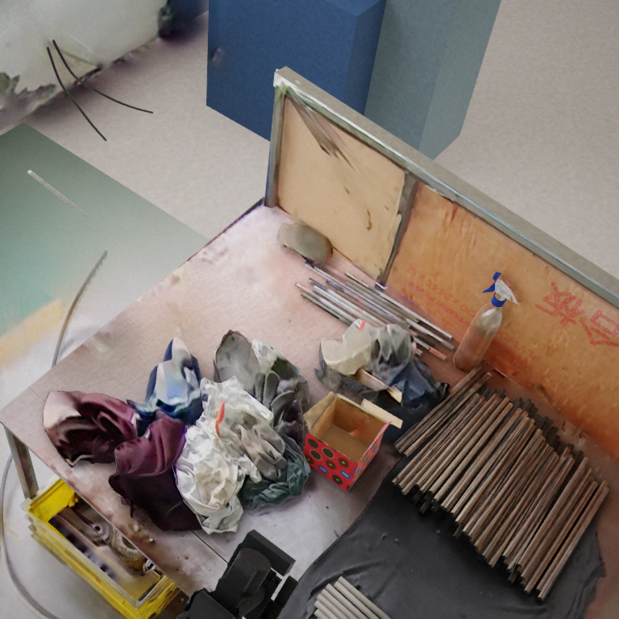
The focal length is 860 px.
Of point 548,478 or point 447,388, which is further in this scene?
point 447,388

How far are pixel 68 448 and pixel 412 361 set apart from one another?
85.6cm

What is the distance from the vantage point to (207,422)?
1.934m

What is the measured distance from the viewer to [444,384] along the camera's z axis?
7.041 ft

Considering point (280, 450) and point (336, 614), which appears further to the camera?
point (280, 450)

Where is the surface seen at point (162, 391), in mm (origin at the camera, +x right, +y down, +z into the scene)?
(-336, 187, 1961)

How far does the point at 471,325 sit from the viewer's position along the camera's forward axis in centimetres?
213.2

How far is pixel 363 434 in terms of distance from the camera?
2030 mm

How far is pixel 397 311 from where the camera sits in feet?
7.628

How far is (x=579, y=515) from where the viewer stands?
1.994 metres

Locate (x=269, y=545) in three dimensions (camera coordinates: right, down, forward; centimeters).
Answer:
(-6.7, 39.6, 144.2)

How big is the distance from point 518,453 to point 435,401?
23.7 centimetres

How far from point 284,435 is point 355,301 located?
19.98 inches

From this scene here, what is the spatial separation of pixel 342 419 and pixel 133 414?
19.16 inches

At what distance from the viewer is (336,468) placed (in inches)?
76.53

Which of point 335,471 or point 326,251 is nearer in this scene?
point 335,471

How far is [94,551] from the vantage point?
7.906 feet
